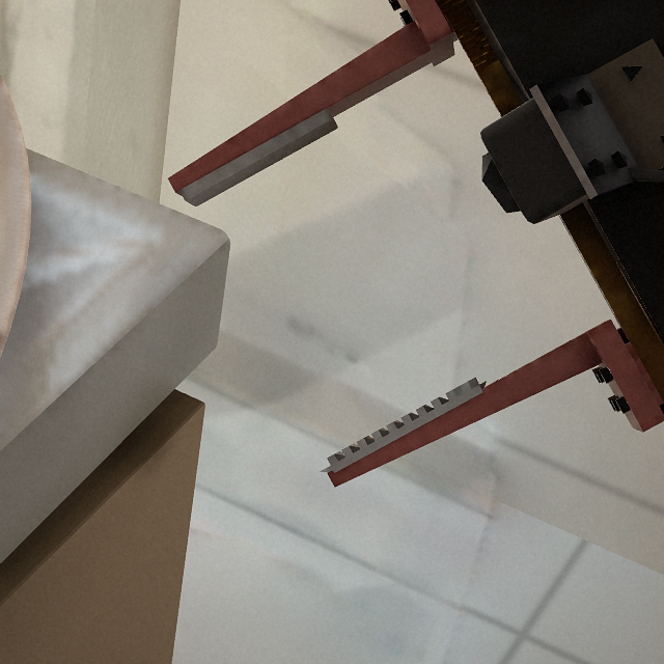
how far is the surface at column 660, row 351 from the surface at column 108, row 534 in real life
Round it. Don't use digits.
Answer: Fourteen centimetres.
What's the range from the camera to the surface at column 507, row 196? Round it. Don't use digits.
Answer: Forty-five centimetres.
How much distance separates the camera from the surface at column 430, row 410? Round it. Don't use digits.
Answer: Forty-nine centimetres.
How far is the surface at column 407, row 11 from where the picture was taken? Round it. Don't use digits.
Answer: Forty-nine centimetres.
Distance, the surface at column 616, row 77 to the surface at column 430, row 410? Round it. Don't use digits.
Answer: Nine centimetres.
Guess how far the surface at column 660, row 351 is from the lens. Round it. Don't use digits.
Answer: Forty-seven centimetres.
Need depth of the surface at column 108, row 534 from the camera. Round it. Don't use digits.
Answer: Fifty-one centimetres.
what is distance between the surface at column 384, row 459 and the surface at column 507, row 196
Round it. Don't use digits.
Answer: Seven centimetres.
